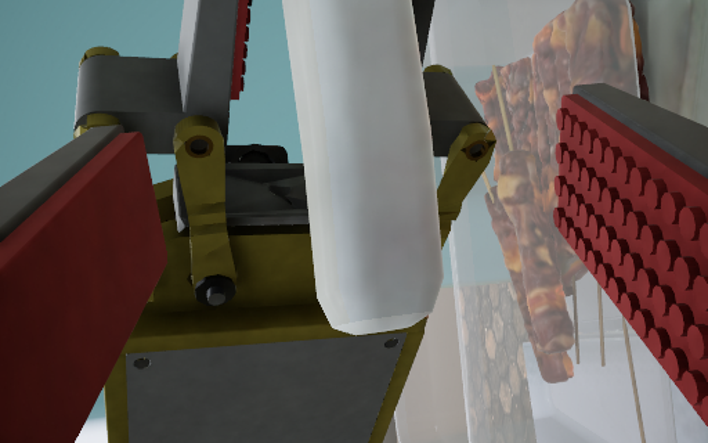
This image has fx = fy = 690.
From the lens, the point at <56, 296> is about 6.8 cm away.
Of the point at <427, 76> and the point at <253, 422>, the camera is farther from the point at <253, 422>.
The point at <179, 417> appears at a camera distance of 20.3 cm.
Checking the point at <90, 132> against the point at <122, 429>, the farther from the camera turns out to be the point at <122, 429>.
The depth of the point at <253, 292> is 18.8 cm.
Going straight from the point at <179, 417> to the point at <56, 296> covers 14.6 cm.
